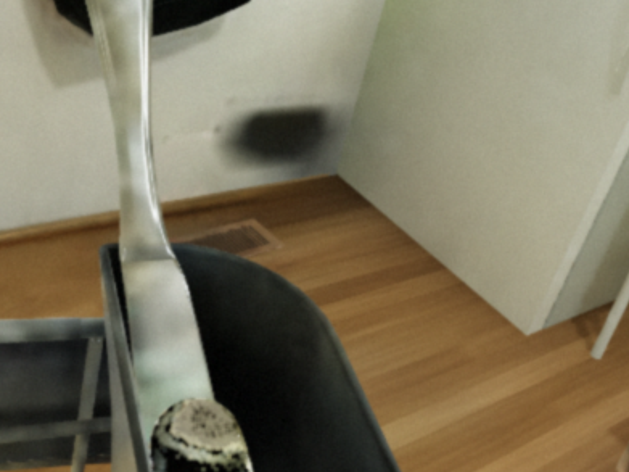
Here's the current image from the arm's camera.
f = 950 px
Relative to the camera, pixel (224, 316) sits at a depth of 10.4in.
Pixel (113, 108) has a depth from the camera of 10.2in.
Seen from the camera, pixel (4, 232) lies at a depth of 79.5in.
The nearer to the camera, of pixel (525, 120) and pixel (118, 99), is pixel (118, 99).
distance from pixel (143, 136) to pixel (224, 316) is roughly 2.1in
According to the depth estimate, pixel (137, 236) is 9.9in from the camera.
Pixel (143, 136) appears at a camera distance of 10.2in.
